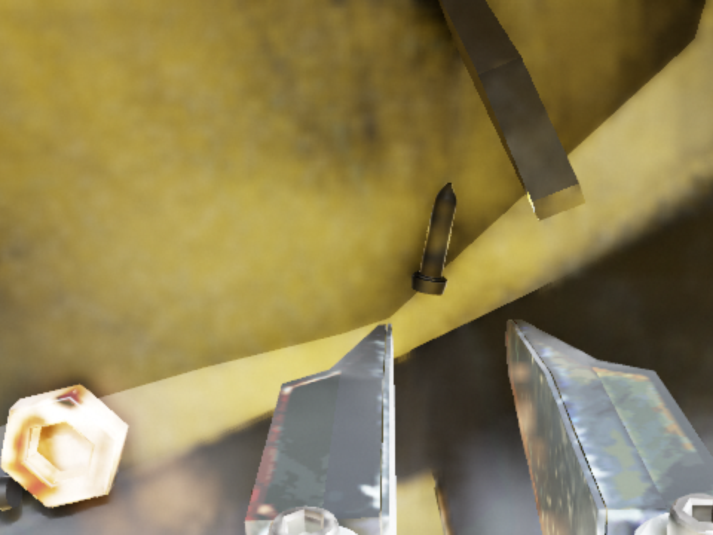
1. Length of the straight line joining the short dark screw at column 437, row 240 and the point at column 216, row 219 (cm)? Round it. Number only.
4
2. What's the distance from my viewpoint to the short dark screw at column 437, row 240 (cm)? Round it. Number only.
17
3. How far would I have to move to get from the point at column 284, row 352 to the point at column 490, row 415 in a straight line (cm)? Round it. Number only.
5
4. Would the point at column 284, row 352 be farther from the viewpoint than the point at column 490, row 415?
Yes.
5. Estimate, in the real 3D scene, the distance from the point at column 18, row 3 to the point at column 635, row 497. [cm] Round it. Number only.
13
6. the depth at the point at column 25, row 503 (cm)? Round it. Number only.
20
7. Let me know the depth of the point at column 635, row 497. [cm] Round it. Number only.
7
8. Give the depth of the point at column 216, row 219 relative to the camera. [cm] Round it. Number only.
17
